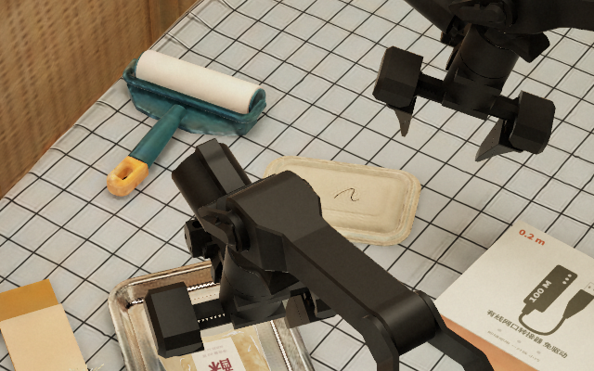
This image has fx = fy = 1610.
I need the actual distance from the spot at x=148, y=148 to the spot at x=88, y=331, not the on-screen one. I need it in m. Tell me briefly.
Approximately 0.27 metres.
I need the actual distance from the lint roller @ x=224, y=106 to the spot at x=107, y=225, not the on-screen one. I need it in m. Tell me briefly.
Approximately 0.22 metres.
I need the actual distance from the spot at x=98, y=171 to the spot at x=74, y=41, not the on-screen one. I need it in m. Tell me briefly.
Approximately 0.58 metres.
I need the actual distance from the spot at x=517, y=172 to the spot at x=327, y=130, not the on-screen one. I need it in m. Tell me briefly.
Approximately 0.23 metres.
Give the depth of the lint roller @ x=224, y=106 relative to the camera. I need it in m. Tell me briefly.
The lint roller @ x=224, y=106 sits about 1.94 metres away.
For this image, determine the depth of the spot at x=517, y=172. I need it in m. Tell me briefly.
I'd estimate 1.88 metres.
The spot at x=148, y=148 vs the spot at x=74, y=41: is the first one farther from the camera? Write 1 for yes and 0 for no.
0
